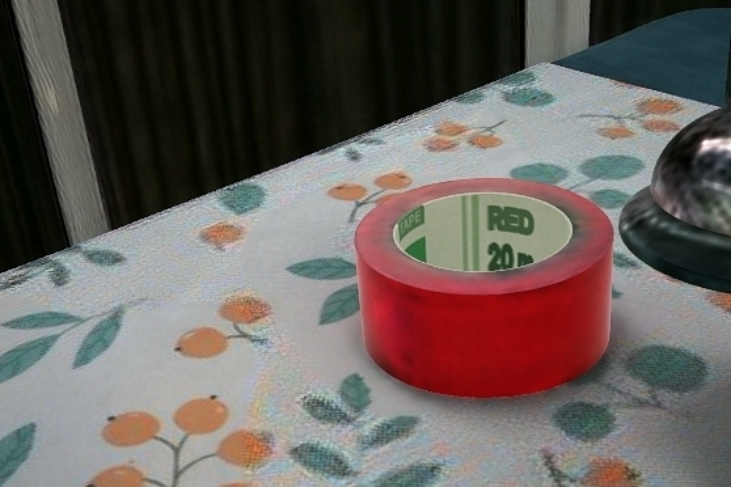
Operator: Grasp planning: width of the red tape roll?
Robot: 9.4 cm.
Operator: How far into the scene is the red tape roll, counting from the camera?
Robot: 34.8 cm.
